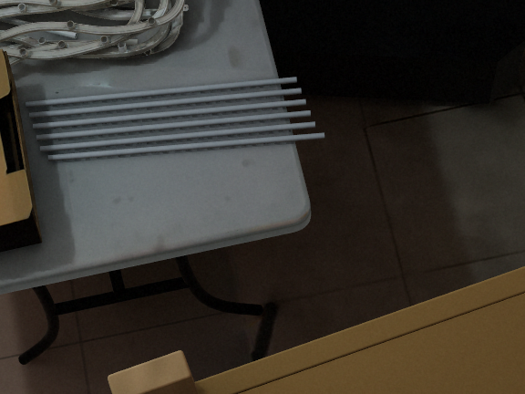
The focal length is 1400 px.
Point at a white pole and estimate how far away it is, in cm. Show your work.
Pixel: (311, 136)
Endpoints: (48, 158), (324, 135)
Apparent span = sqrt((324 - 48)**2 + (158 - 135)**2) = 277 px
Real span ~ 49.7 cm
Distance from the camera = focal length * real span / apparent span = 1400 * 49.7 / 277 = 251.2 cm
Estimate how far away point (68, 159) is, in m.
2.533
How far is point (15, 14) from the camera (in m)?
2.583
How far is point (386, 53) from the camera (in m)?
3.086
